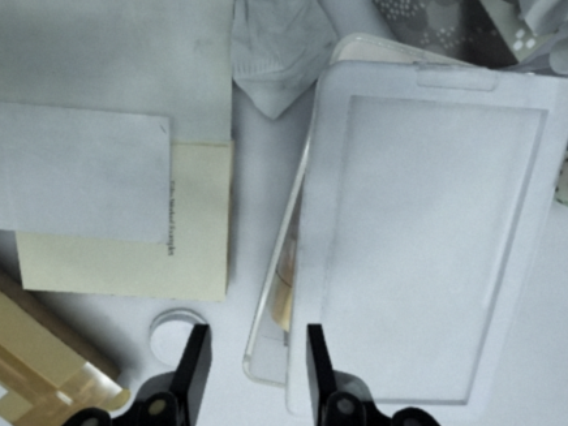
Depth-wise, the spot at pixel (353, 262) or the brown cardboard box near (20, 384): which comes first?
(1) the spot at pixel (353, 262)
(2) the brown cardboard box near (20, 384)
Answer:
(1) the spot at pixel (353, 262)
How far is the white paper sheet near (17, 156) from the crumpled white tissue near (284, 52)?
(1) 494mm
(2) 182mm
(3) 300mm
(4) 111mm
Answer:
(3) 300mm
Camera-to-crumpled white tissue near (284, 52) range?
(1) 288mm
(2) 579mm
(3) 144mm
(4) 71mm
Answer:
(1) 288mm
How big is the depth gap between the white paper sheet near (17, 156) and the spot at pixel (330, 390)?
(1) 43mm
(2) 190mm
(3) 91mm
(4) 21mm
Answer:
(2) 190mm
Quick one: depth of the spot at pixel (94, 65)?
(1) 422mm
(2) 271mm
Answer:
(2) 271mm
